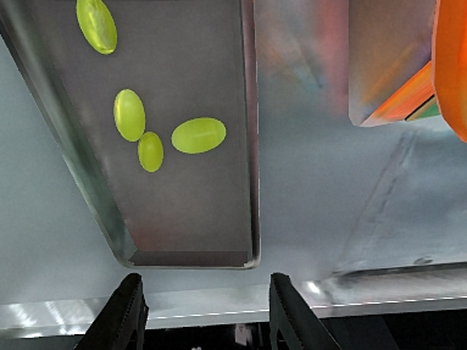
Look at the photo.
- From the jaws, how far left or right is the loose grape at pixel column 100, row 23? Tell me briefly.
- 50 mm to the left or so.
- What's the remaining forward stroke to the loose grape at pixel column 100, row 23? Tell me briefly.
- Estimated 91 mm.
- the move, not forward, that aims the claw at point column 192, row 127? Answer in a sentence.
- Shift 7 mm to the left and 13 mm up.
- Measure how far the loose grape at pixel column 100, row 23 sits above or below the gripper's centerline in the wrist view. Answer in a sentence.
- Shift 68 mm up to line up.
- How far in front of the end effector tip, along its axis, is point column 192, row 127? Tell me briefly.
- Roughly 89 mm ahead of the tips.
